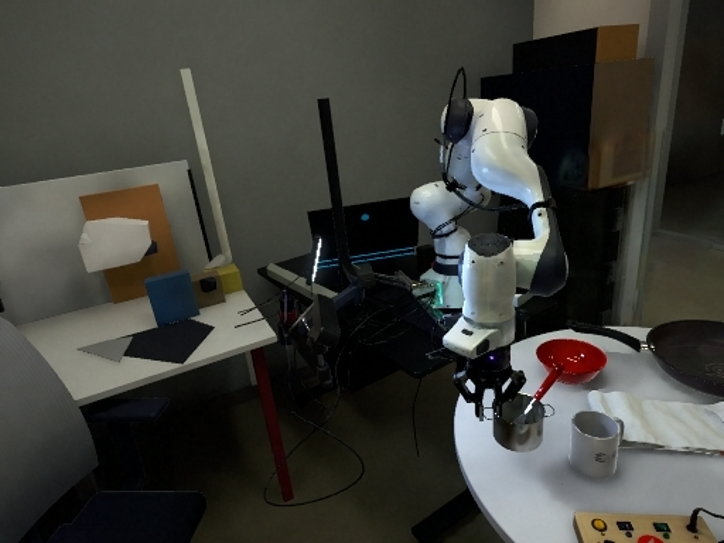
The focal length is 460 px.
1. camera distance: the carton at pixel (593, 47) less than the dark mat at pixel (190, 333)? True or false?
false
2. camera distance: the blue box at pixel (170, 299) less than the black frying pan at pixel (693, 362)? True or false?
false
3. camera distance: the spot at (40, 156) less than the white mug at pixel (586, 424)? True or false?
false
